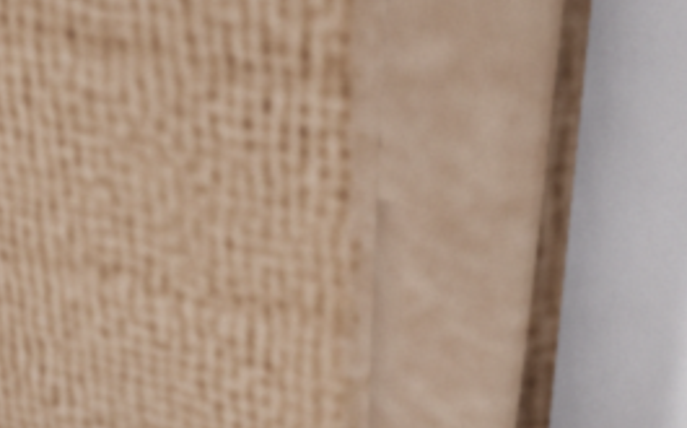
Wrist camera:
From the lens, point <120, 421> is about 149 mm away.
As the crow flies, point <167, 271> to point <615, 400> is 57 mm.
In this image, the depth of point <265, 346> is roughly 135 mm.
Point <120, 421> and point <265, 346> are 26 mm apart.
